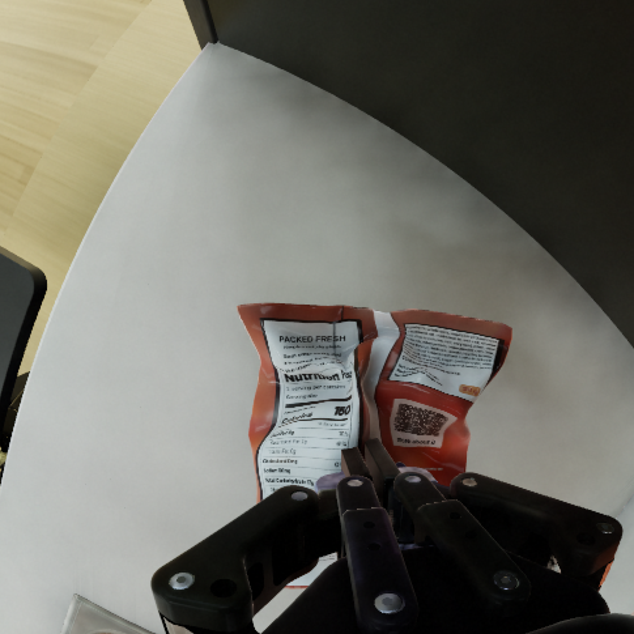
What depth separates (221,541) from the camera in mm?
85

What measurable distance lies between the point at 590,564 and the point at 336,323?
0.472 feet

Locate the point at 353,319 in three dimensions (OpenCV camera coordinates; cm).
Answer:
(1.7, 0.1, 19.0)

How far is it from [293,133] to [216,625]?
288mm

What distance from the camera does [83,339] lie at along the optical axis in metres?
0.27

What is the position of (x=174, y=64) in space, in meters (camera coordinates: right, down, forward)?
(-0.421, -0.820, 1.046)

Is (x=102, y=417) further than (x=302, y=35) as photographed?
Yes

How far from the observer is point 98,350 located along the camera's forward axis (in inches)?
10.74

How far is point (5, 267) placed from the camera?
0.29m

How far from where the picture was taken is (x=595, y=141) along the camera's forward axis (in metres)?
0.15

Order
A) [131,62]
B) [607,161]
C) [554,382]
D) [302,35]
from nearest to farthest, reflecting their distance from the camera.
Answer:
[607,161] < [302,35] < [554,382] < [131,62]

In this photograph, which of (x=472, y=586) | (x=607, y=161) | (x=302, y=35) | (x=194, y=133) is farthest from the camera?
(x=194, y=133)

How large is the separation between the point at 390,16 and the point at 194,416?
28.7 cm

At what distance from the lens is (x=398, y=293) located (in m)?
0.29

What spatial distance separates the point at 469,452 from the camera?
305mm

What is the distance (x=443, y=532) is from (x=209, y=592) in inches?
2.22

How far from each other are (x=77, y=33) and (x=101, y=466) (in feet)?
4.94

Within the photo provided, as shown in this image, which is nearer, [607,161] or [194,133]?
[607,161]

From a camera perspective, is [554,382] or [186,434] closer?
[186,434]

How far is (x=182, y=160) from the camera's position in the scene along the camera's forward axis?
0.27 m

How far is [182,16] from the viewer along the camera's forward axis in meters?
1.03

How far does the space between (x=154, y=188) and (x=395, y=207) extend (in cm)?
17.3

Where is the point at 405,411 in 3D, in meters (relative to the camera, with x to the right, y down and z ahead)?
(0.040, 0.041, 0.171)
